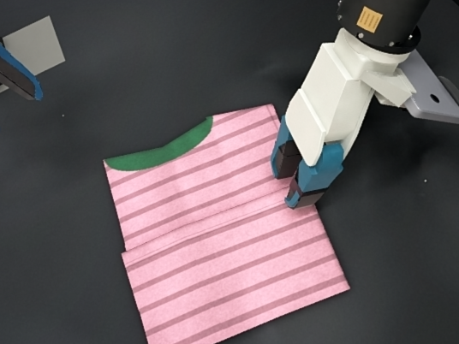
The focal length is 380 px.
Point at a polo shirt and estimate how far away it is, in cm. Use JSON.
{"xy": [186, 226], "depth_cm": 47.1}
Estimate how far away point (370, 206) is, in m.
0.47
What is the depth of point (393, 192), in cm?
47.4
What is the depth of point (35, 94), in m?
0.39
